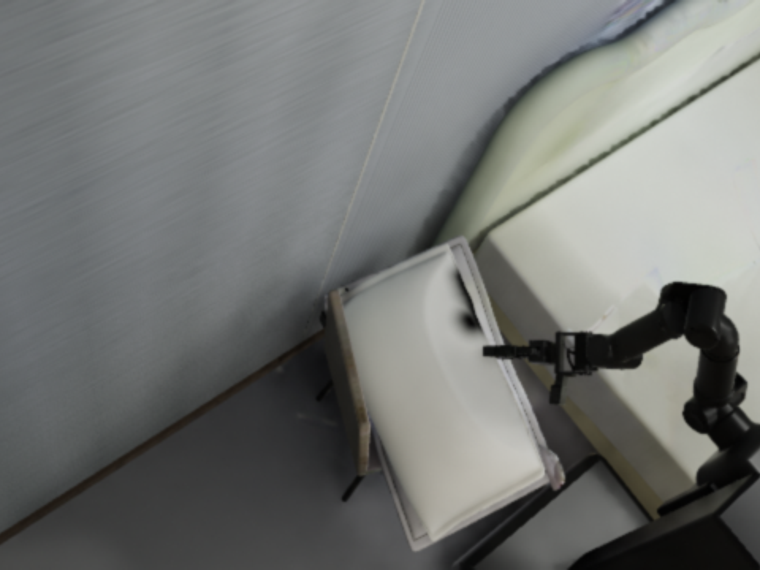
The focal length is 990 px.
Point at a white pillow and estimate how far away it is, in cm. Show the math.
Location: (415, 393)
Opposite edges: (383, 270), (486, 508)
Size in the image = √((486 - 383)² + (508 - 270)²) = 259 px
Actual size ≈ 66.8 cm
Distance from the camera = focal length × actual size / size in the image = 990 × 66.8 / 259 = 255.3 cm
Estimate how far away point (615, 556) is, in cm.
244.9
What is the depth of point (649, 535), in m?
2.33
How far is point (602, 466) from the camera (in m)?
3.05
